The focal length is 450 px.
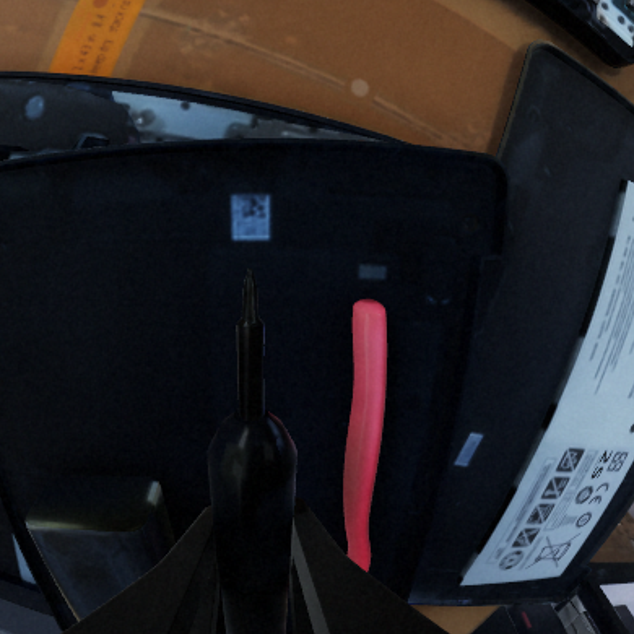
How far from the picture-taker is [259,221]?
136mm

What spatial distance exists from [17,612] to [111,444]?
0.955ft

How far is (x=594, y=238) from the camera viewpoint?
16.7cm

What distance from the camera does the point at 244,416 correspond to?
0.083 metres

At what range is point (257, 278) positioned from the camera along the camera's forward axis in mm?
142

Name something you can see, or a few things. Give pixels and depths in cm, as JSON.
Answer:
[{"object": "black precision screwdriver", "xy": [251, 568], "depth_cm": 8.8}, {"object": "pink cleaning brush", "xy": [364, 403], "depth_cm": 14.3}]

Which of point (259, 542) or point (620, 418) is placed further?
point (620, 418)

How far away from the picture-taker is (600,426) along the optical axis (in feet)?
0.632

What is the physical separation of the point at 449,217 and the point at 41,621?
1.386 feet

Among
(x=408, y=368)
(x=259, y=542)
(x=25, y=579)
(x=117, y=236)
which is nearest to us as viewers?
(x=259, y=542)

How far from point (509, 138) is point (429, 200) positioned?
48 mm

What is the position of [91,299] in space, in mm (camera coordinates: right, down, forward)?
(-75, -6, 137)

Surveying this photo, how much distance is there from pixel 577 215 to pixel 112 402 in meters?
0.199

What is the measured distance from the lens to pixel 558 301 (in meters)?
0.174

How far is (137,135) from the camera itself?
0.127 m

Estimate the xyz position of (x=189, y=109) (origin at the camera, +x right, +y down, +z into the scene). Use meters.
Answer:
(-0.040, -0.068, 0.129)

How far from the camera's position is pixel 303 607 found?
8.5 centimetres
